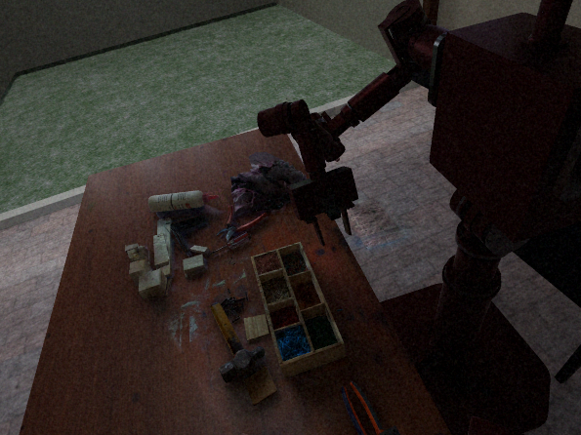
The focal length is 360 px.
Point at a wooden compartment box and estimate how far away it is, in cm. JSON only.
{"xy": [299, 363], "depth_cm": 76.0}
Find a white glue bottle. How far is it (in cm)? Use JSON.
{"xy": [183, 202], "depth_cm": 123.1}
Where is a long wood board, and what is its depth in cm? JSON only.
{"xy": [164, 225], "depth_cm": 120.2}
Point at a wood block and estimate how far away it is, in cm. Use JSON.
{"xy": [153, 289], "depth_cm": 100.0}
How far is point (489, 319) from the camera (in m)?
1.37
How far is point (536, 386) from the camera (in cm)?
118.1
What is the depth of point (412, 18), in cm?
84.4
